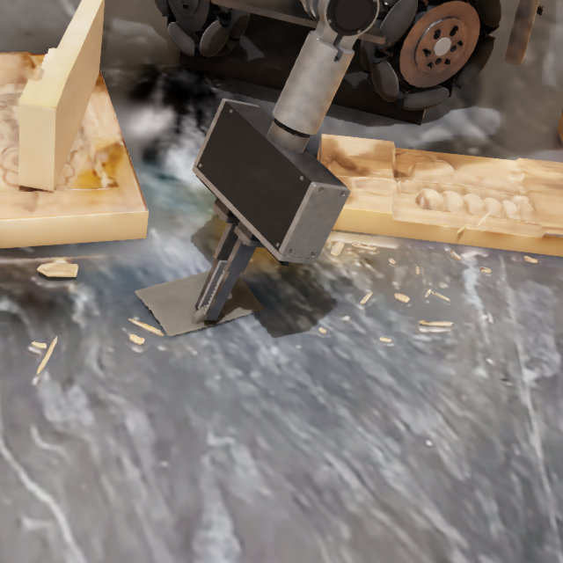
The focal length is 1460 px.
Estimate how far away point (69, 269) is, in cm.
140.5
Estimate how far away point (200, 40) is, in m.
1.680
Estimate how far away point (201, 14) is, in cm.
165.0
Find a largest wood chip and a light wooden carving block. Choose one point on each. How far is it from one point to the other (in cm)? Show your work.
Largest wood chip: at (47, 268), depth ≈ 139.8 cm
Light wooden carving block: at (62, 100), depth ≈ 141.4 cm
Difference across the image ≈ 16.4 cm
Depth difference = 141.4 − 139.8 = 1.6 cm
Total distance = √(difference across the image² + depth difference²) = √(16.4² + 1.6²) = 16.5 cm
